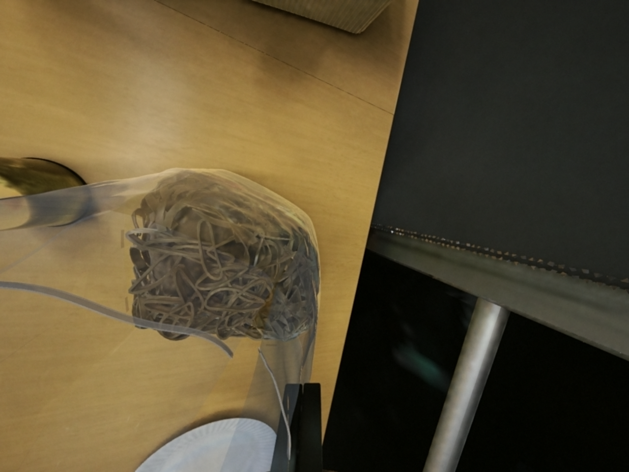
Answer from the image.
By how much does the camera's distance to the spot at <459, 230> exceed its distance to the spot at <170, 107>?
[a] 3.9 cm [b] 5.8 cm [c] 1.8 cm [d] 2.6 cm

a

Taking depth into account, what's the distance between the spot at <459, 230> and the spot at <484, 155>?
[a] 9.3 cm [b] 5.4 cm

a

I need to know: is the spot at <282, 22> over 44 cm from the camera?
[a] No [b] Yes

a

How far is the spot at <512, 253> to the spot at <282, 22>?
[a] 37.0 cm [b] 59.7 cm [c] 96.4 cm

a

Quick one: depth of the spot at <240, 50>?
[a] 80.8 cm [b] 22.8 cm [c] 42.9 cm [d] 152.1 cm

b

